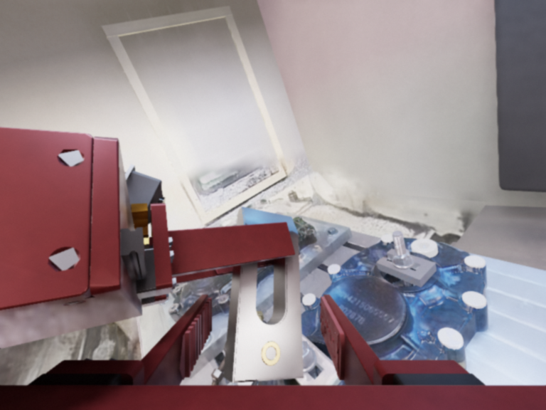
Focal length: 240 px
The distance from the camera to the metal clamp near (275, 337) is 13 centimeters.
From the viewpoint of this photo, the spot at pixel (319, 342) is 33 centimeters away.
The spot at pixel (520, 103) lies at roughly 63 centimeters from the camera.
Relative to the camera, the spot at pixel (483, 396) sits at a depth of 6 centimeters.
